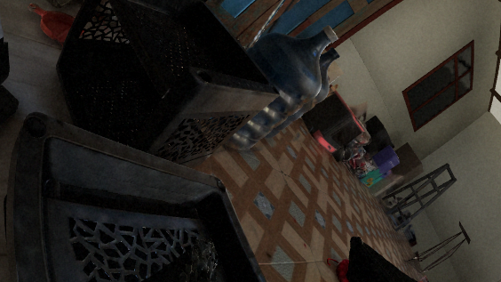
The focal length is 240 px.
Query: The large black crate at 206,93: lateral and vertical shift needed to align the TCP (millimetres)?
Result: left by 91mm and up by 34mm
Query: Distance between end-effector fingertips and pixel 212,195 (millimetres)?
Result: 353mm
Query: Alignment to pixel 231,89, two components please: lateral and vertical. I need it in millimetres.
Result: left by 69mm and up by 32mm
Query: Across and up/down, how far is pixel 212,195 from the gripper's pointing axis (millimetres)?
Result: left by 128mm and down by 160mm
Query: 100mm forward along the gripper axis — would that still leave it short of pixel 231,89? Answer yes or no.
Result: yes
